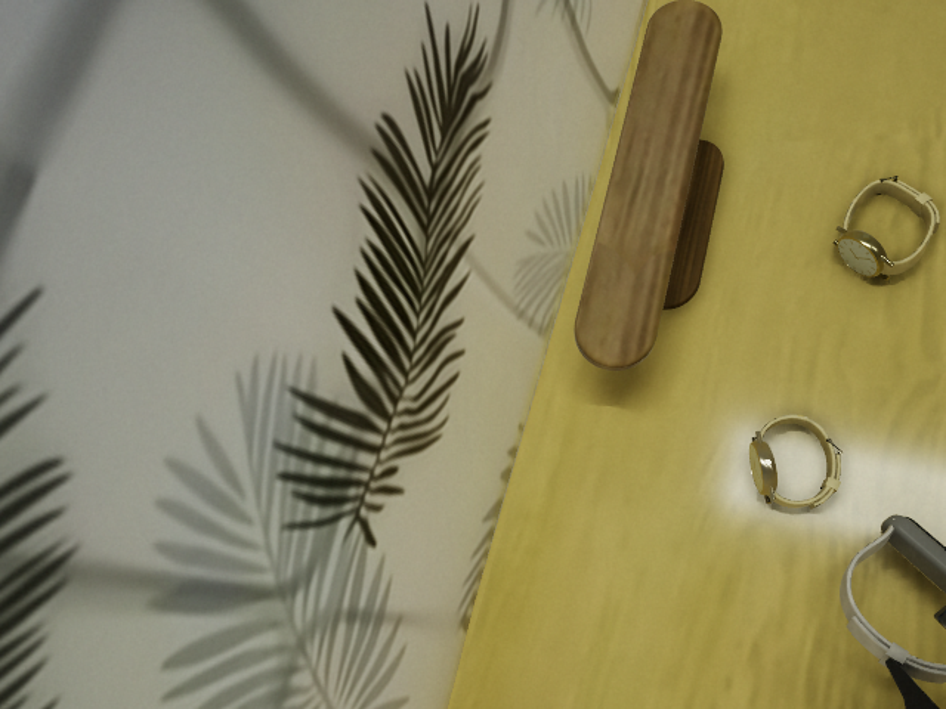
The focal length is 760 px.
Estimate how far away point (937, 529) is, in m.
0.415
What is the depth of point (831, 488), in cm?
43.2
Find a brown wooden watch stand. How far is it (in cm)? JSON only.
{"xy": [649, 281], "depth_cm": 46.6}
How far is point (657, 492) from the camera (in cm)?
48.6
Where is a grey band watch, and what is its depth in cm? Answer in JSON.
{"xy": [921, 541], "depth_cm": 37.7}
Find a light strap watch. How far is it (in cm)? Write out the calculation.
Location: (757, 454)
Edges: (793, 507), (797, 415)
Span in the image = √((797 - 793)² + (507 - 415)²) = 92 px
Real span ≈ 5.4 cm
Distance = focal length · real span / span in the image = 760 · 5.4 / 92 = 44.6 cm
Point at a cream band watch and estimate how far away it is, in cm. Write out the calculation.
Location: (862, 260)
Edges: (859, 274), (912, 187)
Span in the image = √((912 - 859)² + (274 - 187)²) = 102 px
Real span ≈ 6.2 cm
Distance = focal length · real span / span in the image = 760 · 6.2 / 102 = 46.2 cm
